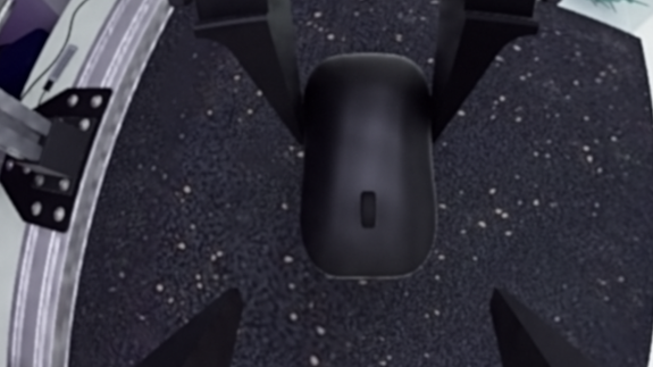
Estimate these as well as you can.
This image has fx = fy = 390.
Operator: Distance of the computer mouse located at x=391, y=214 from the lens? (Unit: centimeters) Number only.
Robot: 16.9
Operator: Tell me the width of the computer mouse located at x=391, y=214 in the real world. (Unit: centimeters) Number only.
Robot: 5.9
